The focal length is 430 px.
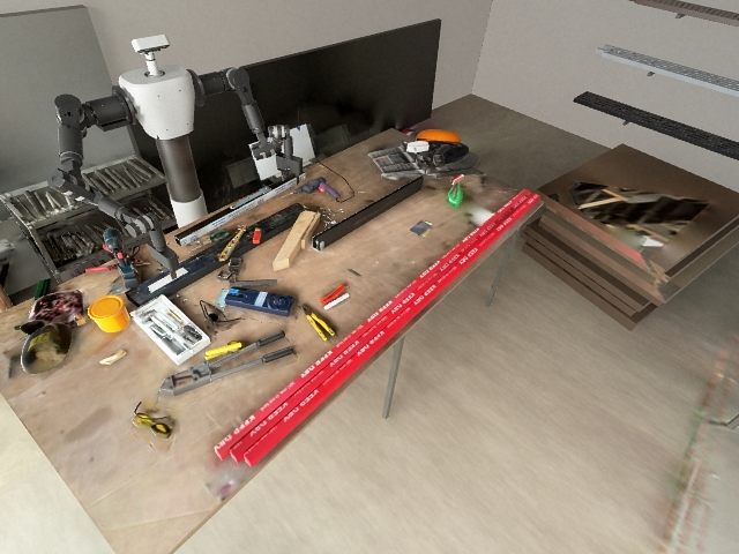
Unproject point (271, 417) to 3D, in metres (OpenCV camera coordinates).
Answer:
(-0.330, 0.475, 1.467)

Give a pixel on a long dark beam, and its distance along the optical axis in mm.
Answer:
(210, 260), 1987 mm

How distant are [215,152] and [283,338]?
87.46 inches

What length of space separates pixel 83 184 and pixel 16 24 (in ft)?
4.36

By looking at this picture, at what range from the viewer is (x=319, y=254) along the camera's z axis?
7.006 ft

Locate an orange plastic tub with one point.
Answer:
[107, 308]

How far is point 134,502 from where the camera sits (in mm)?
1287

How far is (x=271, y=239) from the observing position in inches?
86.28

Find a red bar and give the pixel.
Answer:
(322, 391)

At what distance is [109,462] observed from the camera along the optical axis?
1364 millimetres

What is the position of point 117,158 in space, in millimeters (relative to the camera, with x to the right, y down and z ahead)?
(-1741, -817, 2992)

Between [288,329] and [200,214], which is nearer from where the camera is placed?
[288,329]

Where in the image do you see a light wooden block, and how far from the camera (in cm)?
[306,222], 222.3 cm

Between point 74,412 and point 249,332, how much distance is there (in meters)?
0.64

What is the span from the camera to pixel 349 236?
2.25 m

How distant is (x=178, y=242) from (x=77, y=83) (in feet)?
4.49

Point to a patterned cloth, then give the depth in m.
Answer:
(58,311), 1.733 m

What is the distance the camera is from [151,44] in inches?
74.12

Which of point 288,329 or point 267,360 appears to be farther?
point 288,329

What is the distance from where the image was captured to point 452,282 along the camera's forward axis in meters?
2.06

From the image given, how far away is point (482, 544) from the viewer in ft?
6.74

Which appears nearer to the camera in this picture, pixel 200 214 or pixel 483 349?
pixel 200 214
